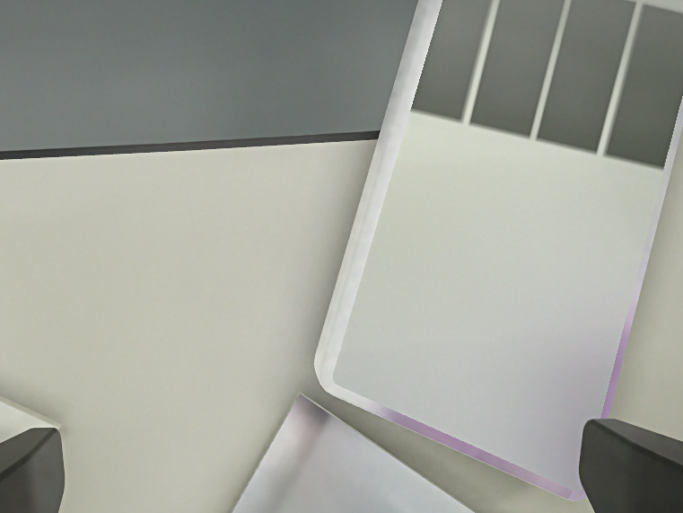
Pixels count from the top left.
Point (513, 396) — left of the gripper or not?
no
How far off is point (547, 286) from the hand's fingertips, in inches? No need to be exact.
Something like 3 in.
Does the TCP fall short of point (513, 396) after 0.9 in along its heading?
yes
